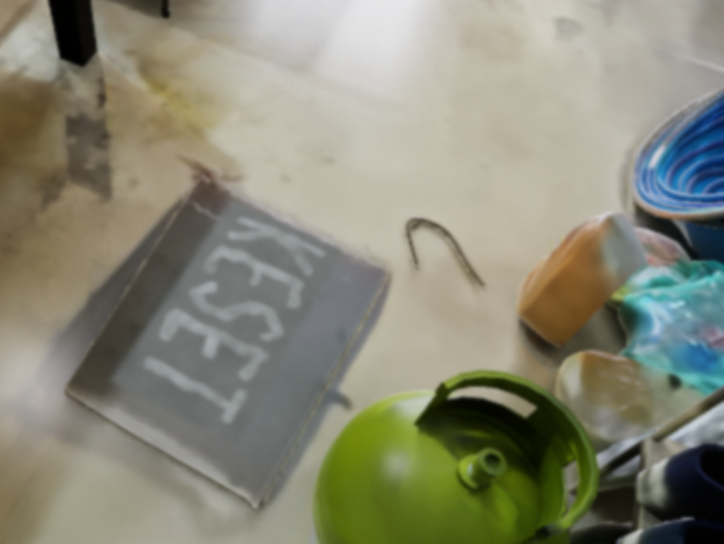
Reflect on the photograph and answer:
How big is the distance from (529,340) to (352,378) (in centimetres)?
29.7

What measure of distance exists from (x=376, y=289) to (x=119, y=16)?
77.1 cm

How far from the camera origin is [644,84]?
5.237ft

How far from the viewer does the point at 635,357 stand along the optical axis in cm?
102.1

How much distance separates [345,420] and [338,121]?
603mm

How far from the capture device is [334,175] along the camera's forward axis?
1.25m

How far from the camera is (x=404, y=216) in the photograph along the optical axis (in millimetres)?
1226

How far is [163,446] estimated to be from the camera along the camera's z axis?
867mm

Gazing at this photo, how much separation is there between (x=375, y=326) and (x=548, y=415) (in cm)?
41.2

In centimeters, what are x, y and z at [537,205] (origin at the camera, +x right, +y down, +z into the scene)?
(29.3, -10.6, 131.3)

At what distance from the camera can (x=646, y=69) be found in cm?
163.1

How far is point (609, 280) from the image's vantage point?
38.86 inches

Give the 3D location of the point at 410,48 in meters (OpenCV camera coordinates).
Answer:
(0.078, -0.440, 1.505)

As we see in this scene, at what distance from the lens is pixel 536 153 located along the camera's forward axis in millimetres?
1396
